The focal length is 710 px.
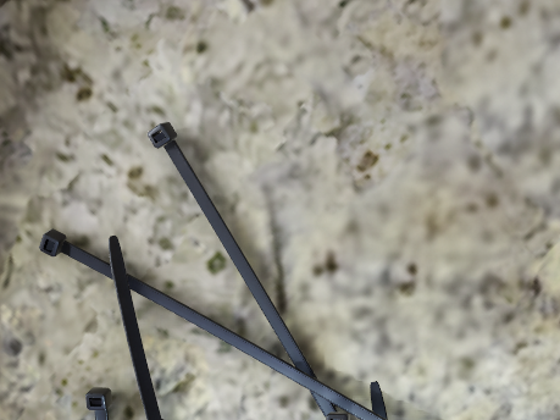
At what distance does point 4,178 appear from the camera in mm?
245

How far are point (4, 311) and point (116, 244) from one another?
4.8cm

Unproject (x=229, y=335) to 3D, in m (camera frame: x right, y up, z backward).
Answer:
(-0.017, -0.042, -0.239)

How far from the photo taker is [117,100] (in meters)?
0.240

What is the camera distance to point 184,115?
0.239 metres

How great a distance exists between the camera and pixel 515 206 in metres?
0.235

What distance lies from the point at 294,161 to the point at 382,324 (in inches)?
2.48

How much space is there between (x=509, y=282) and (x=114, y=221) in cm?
13.6

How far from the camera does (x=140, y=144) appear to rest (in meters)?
0.241

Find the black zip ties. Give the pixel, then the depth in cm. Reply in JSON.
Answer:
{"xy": [122, 283], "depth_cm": 23.8}

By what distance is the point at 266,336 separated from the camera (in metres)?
0.244

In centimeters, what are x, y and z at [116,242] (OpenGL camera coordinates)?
(-5.4, -1.1, -23.9)

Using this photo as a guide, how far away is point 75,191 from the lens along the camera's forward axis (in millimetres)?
244

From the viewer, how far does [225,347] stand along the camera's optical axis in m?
0.245

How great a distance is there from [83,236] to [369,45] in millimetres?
115
